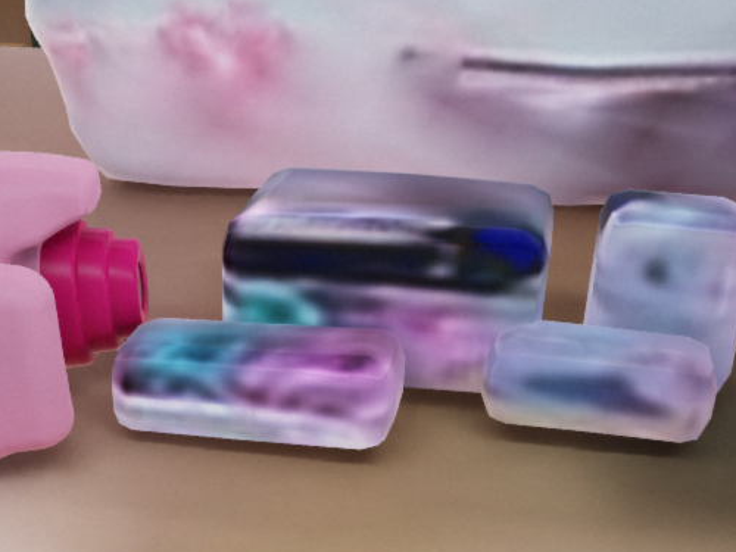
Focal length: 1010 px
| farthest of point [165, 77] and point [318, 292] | point [165, 77] |
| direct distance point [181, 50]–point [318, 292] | 0.137 m |
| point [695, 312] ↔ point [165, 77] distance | 0.192 m |
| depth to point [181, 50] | 0.330 m |
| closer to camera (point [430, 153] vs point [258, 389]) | point [258, 389] |
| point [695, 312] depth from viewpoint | 0.227 m |
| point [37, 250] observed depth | 0.223 m |
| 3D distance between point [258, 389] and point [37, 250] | 0.059 m |
